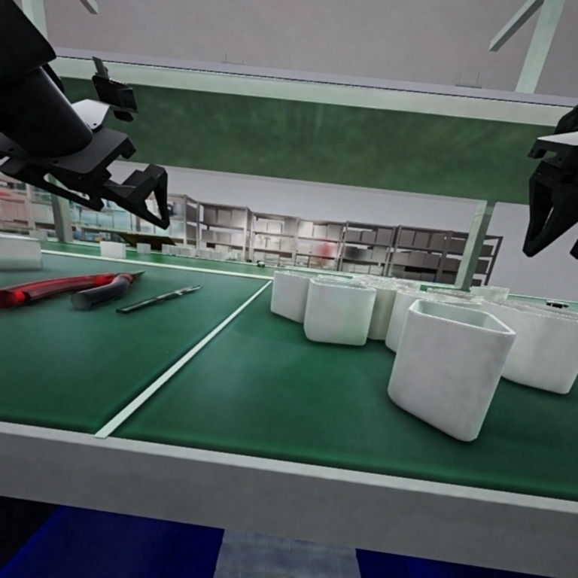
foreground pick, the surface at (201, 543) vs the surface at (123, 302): the surface at (123, 302)
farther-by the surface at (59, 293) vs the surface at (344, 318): 41 mm
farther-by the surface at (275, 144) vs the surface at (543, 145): 377 mm
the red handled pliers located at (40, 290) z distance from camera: 134 mm
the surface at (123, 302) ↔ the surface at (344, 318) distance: 196 mm
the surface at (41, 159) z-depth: 151 mm
